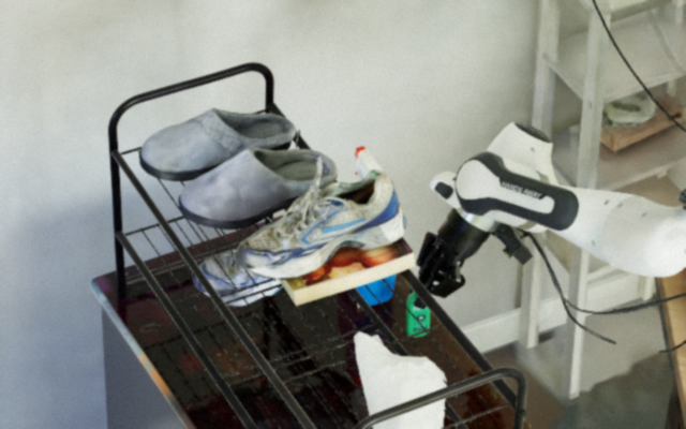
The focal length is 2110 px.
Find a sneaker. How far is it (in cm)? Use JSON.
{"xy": [378, 218], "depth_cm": 319.5}
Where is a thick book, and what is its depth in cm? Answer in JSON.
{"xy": [326, 279], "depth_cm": 317.0}
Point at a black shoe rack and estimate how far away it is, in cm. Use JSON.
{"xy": [518, 375], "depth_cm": 295.6}
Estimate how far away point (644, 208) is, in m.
3.04
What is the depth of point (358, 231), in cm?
320.5
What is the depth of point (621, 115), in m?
4.22
